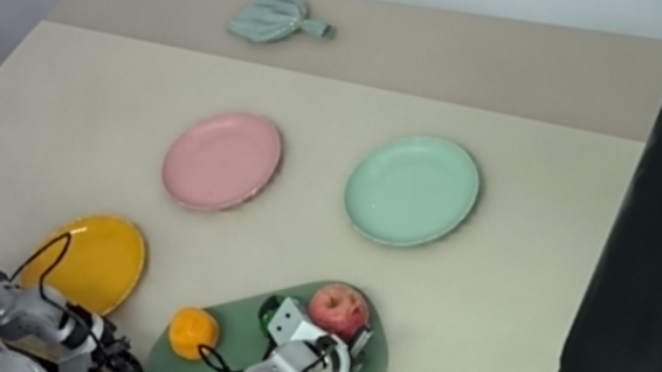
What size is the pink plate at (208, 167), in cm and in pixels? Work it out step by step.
Physical size ≈ 18.9 cm
Opposite edges: (165, 189), (276, 133)
Size in the image = √((276 − 165)² + (189 − 133)²) = 124 px
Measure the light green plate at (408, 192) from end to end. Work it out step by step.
Physical size ≈ 18.6 cm
Opposite edges: (343, 191), (476, 191)
Size in the image = 476 − 343 = 133 px
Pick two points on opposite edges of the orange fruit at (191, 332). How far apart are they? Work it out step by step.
Physical size ≈ 6.5 cm
Opposite edges: (170, 322), (215, 344)
Size in the image = √((215 − 170)² + (344 − 322)²) = 50 px
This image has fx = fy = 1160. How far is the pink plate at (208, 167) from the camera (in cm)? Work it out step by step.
Depth = focal length × physical size ÷ size in the image = 1160 × 18.9 ÷ 124 = 176.8 cm
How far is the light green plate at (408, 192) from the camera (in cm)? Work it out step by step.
Depth = focal length × physical size ÷ size in the image = 1160 × 18.6 ÷ 133 = 162.2 cm
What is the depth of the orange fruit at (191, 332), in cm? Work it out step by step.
Depth = focal length × physical size ÷ size in the image = 1160 × 6.5 ÷ 50 = 150.8 cm
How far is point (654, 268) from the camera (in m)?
0.82
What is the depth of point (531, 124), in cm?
164.2
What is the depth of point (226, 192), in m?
1.73
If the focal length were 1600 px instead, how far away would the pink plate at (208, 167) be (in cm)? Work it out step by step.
Depth = focal length × physical size ÷ size in the image = 1600 × 18.9 ÷ 124 = 243.9 cm
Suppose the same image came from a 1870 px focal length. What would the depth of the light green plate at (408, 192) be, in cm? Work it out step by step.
Depth = focal length × physical size ÷ size in the image = 1870 × 18.6 ÷ 133 = 261.5 cm
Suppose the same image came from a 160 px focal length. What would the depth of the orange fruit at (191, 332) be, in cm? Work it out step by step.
Depth = focal length × physical size ÷ size in the image = 160 × 6.5 ÷ 50 = 20.8 cm
